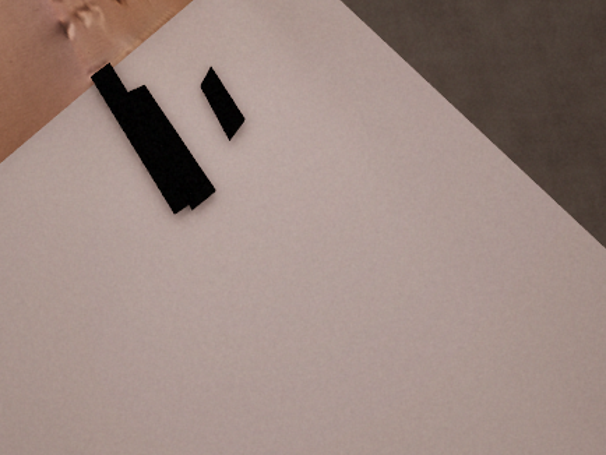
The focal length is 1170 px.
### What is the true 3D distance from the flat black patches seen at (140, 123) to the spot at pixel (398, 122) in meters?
~0.30 m

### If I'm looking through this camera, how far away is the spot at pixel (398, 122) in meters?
~1.37 m

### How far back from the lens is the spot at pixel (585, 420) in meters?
~1.29 m

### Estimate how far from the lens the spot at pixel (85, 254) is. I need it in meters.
~1.29 m

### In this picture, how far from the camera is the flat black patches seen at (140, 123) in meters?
~1.33 m

